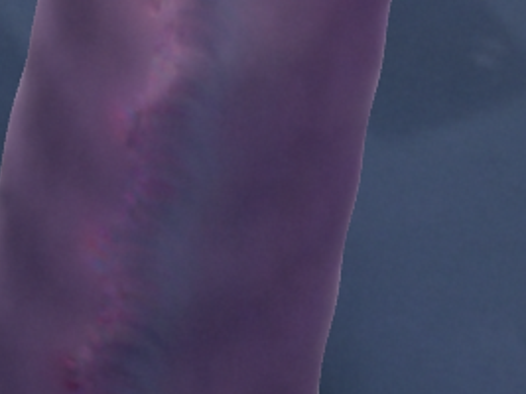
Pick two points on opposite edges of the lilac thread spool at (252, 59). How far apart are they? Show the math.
True span ≈ 4.3 cm
Edge pixels: (33, 17), (378, 84)
Apparent span = √((378 - 33)² + (84 - 17)²) = 351 px
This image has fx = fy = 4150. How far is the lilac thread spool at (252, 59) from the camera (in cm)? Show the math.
Distance from the camera = focal length × true span / apparent span = 4150 × 4.3 / 351 = 50.8 cm
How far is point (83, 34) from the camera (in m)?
0.504
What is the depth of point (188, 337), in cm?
51.7
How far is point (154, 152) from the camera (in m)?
0.504
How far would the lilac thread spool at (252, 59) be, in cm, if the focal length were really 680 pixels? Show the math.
Distance from the camera = focal length × true span / apparent span = 680 × 4.3 / 351 = 8.3 cm
